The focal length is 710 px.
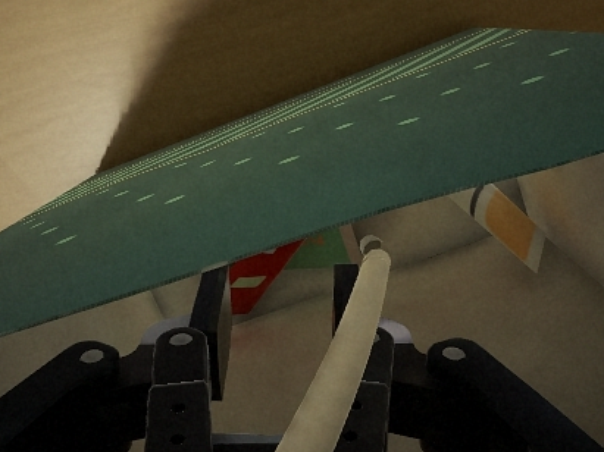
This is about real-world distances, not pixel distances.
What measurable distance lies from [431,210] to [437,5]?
104 millimetres

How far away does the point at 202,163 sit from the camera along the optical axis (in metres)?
0.23

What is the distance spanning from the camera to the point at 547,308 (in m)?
0.28

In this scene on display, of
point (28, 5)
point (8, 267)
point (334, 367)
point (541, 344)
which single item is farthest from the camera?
point (28, 5)

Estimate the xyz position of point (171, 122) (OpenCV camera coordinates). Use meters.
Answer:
(-0.067, -0.053, 0.366)

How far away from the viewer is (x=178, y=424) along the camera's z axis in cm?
13.0

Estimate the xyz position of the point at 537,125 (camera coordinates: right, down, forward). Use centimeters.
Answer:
(4.1, -1.8, 12.3)

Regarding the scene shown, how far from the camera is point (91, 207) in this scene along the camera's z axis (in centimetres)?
22.1

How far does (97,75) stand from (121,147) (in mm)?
38

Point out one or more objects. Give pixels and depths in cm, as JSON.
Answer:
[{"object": "white packet", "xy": [494, 207], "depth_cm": 31.6}]

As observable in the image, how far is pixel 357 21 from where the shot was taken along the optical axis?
35.0cm

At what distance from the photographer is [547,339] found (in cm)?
26.3

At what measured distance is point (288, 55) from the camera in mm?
355

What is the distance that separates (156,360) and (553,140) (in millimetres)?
95

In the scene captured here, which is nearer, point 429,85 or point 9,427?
point 9,427

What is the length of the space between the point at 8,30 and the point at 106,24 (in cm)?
4.9

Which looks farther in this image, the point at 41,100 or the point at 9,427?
the point at 41,100

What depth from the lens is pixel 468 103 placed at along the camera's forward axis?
0.546ft
